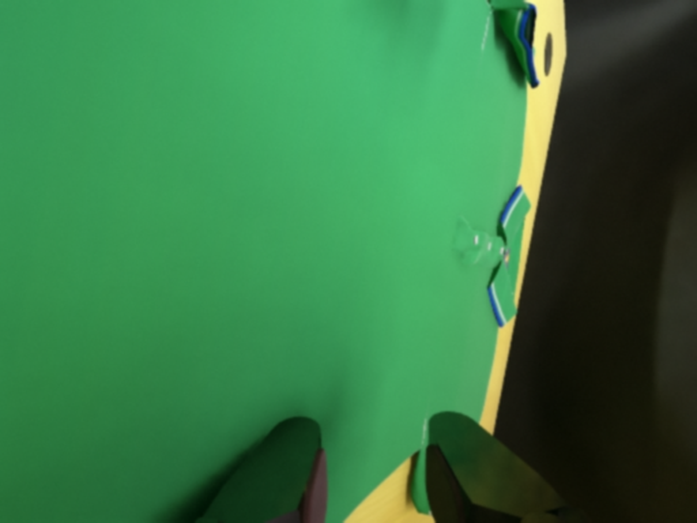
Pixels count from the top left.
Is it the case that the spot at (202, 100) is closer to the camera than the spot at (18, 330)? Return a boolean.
False
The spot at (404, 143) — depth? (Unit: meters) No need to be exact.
0.20
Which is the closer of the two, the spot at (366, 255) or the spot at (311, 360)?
spot at (311, 360)
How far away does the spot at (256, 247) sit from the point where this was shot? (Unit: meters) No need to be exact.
0.13
